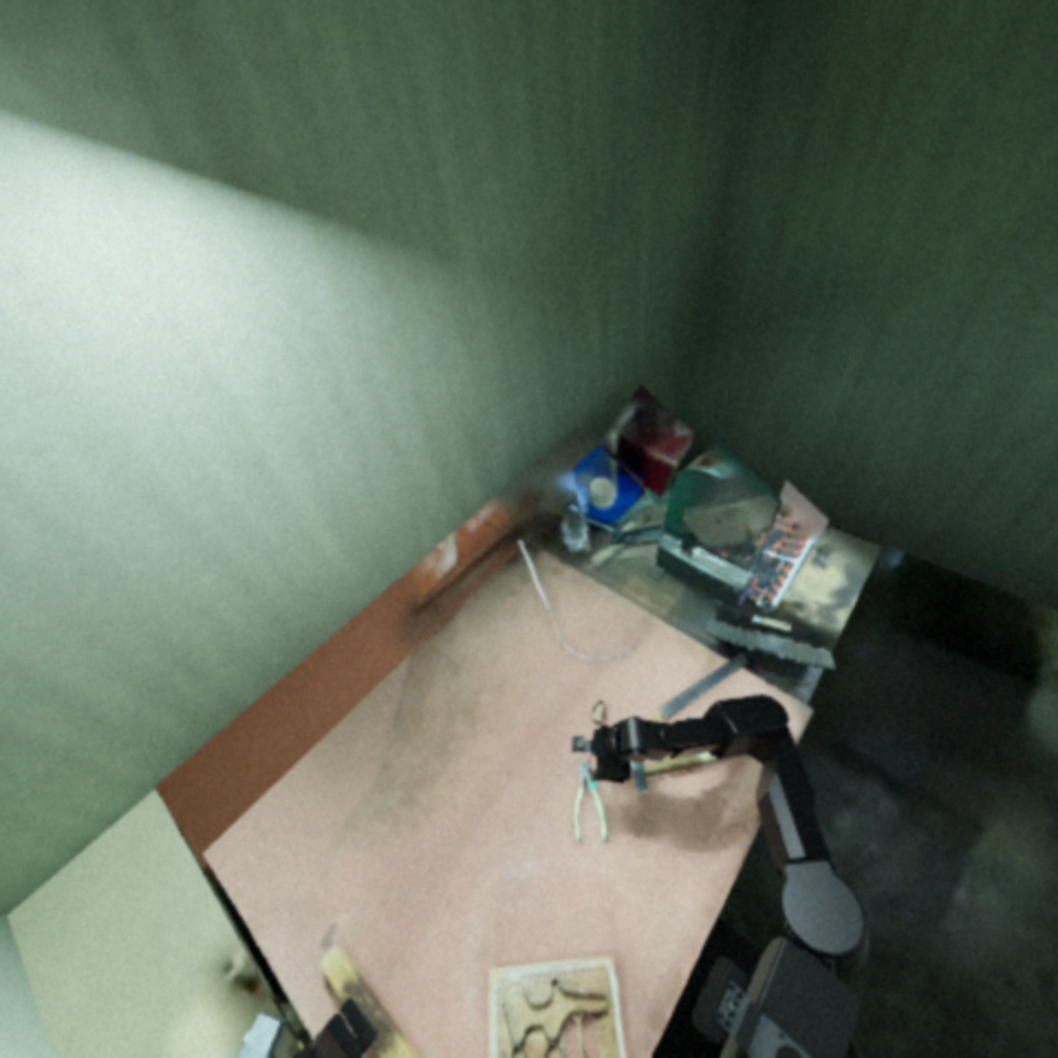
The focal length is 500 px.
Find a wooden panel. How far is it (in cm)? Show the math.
Location: (543, 1003)
Endpoints: (489, 1006), (621, 1006)
Size in the image = 621 - 489 = 132 px
Real size ≈ 24.2 cm
Distance = focal length · real size / size in the image = 500 · 24.2 / 132 = 91.7 cm
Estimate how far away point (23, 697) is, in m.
0.999
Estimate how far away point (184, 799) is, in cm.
128.9
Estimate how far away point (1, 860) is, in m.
1.094
